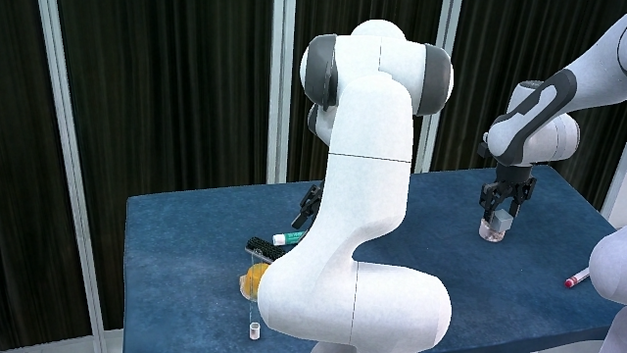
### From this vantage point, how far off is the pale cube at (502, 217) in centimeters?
Approximately 152 cm

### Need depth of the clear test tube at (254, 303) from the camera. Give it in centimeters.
Approximately 120 cm

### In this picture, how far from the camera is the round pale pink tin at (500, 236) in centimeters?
Approximately 155 cm

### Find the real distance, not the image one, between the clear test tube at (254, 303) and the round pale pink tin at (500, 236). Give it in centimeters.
Approximately 66 cm

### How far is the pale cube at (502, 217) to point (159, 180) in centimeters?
Approximately 92 cm

